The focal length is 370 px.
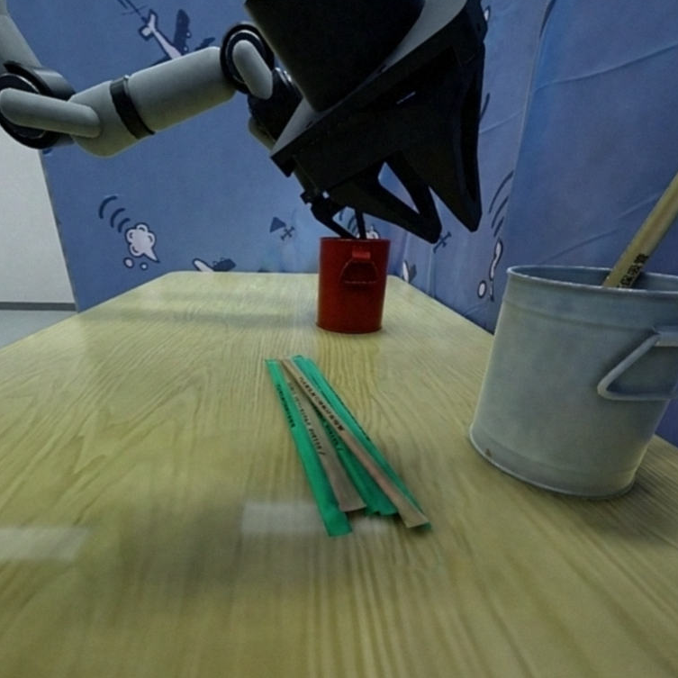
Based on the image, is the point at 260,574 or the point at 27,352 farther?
the point at 27,352

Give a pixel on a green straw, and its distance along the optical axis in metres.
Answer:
(333,438), 0.243 metres

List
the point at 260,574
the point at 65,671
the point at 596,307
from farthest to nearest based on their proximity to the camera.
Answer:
1. the point at 596,307
2. the point at 260,574
3. the point at 65,671

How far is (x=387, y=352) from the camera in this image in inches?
17.11

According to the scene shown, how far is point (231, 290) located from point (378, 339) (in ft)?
1.312

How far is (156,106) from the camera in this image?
47.2 centimetres

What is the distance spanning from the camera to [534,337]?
208 millimetres

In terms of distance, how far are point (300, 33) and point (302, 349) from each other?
0.307 meters

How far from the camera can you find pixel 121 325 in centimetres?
48.4

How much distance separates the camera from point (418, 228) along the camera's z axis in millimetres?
227

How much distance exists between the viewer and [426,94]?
0.519 ft

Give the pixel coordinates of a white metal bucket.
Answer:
[605,397]

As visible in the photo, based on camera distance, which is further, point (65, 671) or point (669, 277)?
point (669, 277)

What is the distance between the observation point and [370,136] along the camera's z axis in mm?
173

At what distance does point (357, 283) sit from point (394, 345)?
0.091 metres

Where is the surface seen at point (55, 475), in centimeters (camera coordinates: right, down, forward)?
(-16.8, 8.2, 19.2)

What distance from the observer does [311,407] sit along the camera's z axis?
0.286 meters

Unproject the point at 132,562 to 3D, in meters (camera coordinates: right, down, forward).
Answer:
(-0.093, 0.101, 0.144)

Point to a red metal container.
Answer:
(339,282)

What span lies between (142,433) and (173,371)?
114mm

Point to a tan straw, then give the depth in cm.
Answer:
(657, 225), 25.1 cm
